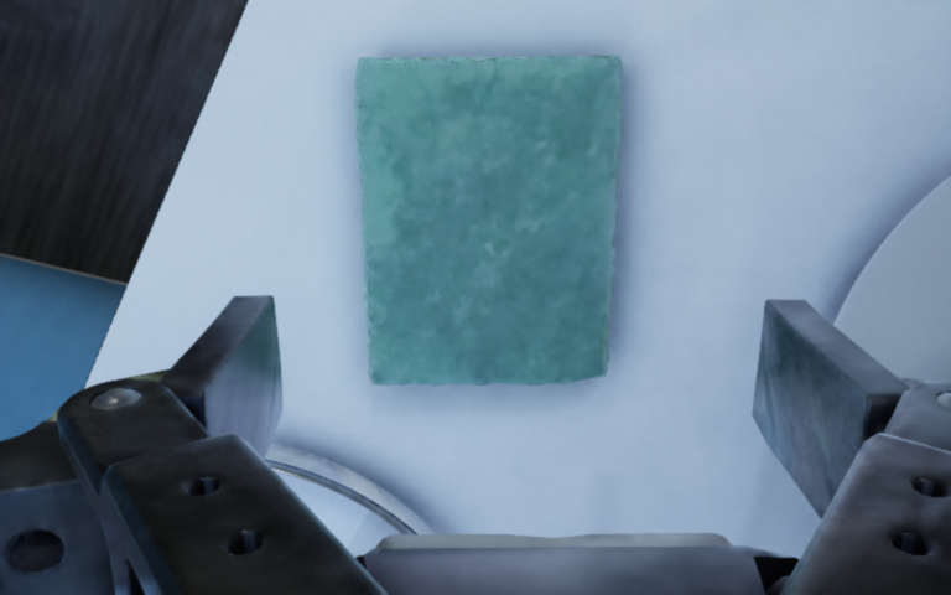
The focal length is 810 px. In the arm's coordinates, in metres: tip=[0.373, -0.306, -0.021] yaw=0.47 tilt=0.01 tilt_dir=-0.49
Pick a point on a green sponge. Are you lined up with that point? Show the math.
Green sponge: at (498, 282)
Spot straight below the gripper: (503, 253)
Error right in the picture ≈ 0.000 m
Error up in the picture ≈ -0.008 m
Picture right, in the arm's axes = (cos(yaw), sin(yaw)) = (cos(0.47), sin(0.47)) = (0.892, 0.453)
Picture up, in the arm's axes = (-sin(yaw), cos(yaw)) = (-0.453, 0.892)
Move = error right × picture right + error up × picture up = 0.000 × (0.892, 0.453) + (-0.008) × (-0.453, 0.892) = (0.004, -0.007) m
Goal = tip + move = (0.373, -0.306) + (0.004, -0.007) = (0.377, -0.313) m
Length of the move = √(0.004² + (-0.007)²) = 0.008 m
Lined up (within 0.02 m)? 0.008 < 0.02, so yes
